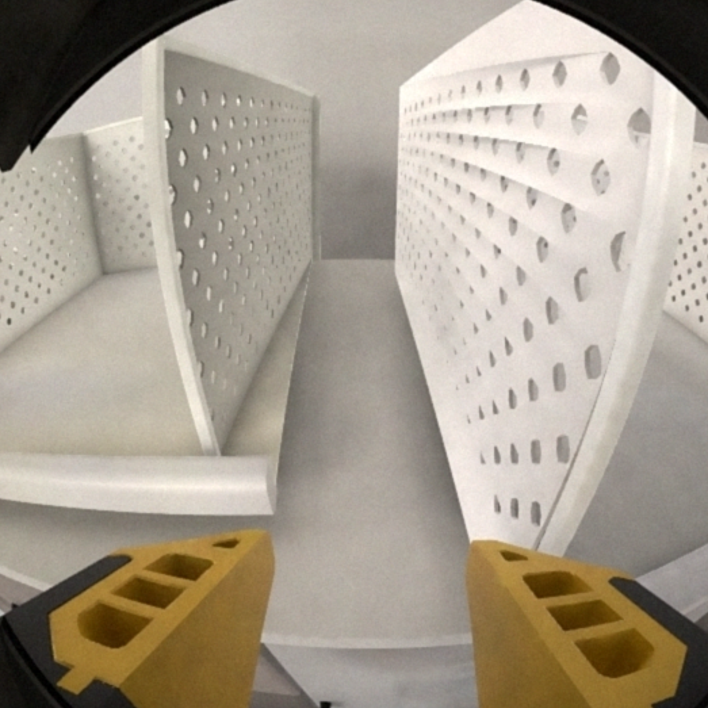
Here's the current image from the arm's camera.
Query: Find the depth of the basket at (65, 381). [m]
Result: 0.269 metres
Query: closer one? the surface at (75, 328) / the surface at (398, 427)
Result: the surface at (398, 427)
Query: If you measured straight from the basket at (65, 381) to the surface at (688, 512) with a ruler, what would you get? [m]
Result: 0.418 metres
